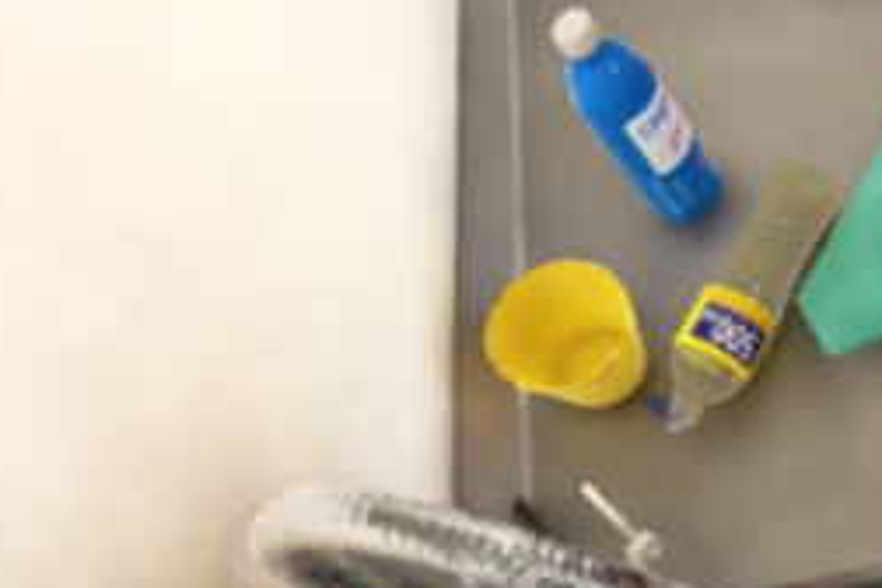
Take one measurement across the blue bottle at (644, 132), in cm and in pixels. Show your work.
True size ≈ 5.9 cm
Opposite edges: (612, 154), (678, 110)
Size in the image = √((678 - 612)² + (154 - 110)²) = 79 px
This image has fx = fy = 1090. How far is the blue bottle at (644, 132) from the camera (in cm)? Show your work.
Depth = focal length × true size / size in the image = 1090 × 5.9 / 79 = 81.4 cm
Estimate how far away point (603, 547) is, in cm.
77.1
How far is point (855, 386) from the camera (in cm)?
75.1
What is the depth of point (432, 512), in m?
0.297
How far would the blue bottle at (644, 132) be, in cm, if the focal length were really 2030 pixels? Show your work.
Depth = focal length × true size / size in the image = 2030 × 5.9 / 79 = 151.6 cm
